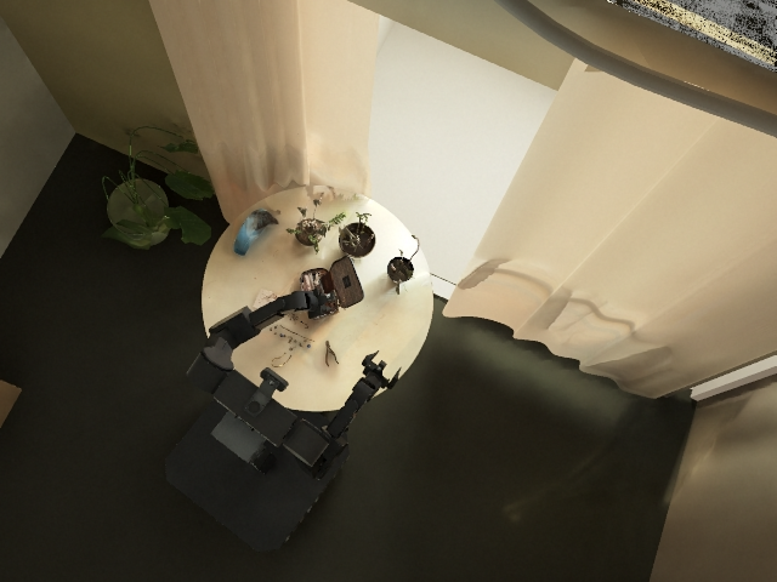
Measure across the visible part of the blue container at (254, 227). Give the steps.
Real size: about 20.6 cm
Edge pixels: (233, 247), (270, 213)
Apparent size = sqrt((270 - 233)^2 + (247 - 213)^2) = 50 px
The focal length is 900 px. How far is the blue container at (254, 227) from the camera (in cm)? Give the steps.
Distance from the camera = focal length * real size / apparent size = 900 * 20.6 / 50 = 370.8 cm
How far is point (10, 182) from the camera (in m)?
3.967
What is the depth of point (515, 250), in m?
3.123
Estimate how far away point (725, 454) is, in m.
3.665
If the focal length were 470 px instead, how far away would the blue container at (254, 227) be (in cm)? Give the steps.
Distance from the camera = focal length * real size / apparent size = 470 * 20.6 / 50 = 193.6 cm
